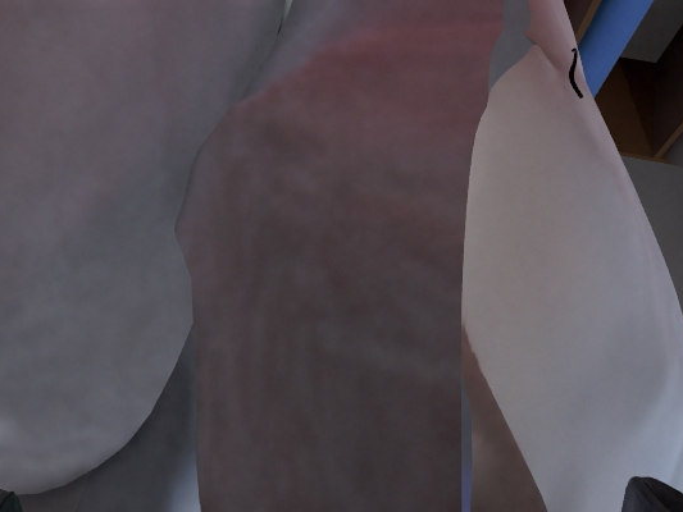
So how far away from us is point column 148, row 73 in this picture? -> approximately 238 millimetres
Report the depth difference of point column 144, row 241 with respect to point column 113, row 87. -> approximately 50 millimetres
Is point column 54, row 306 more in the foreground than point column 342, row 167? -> no
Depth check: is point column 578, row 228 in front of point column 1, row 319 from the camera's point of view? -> yes
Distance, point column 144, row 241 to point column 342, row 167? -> approximately 190 millimetres
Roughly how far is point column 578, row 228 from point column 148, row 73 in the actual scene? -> approximately 152 millimetres
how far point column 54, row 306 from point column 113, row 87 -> approximately 69 millimetres
